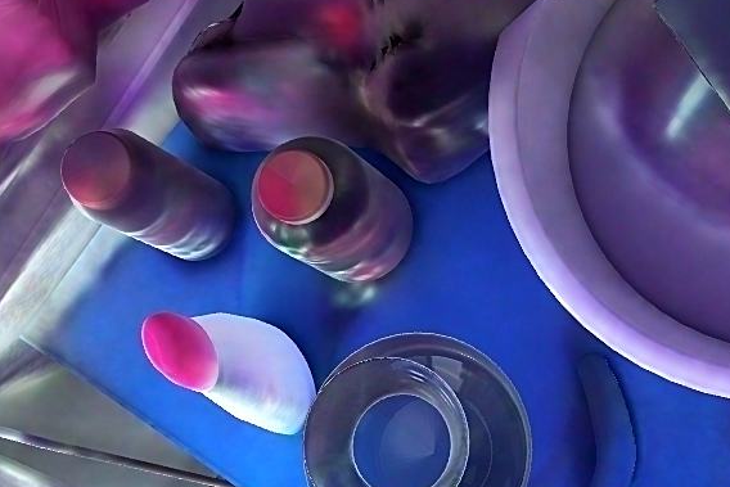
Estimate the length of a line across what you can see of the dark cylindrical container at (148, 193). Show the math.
Real size ≈ 6.2 cm
Edge pixels: (130, 236), (167, 151)
Size in pixels = √((167 − 130)² + (236 − 151)²) = 93 px
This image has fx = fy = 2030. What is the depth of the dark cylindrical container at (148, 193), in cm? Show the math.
Depth = focal length × real size / size in pixels = 2030 × 6.2 / 93 = 135.3 cm
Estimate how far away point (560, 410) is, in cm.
141.8
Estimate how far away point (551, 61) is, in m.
1.37
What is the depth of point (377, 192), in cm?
135.1
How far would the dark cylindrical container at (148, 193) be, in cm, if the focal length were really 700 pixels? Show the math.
Depth = focal length × real size / size in pixels = 700 × 6.2 / 93 = 46.7 cm
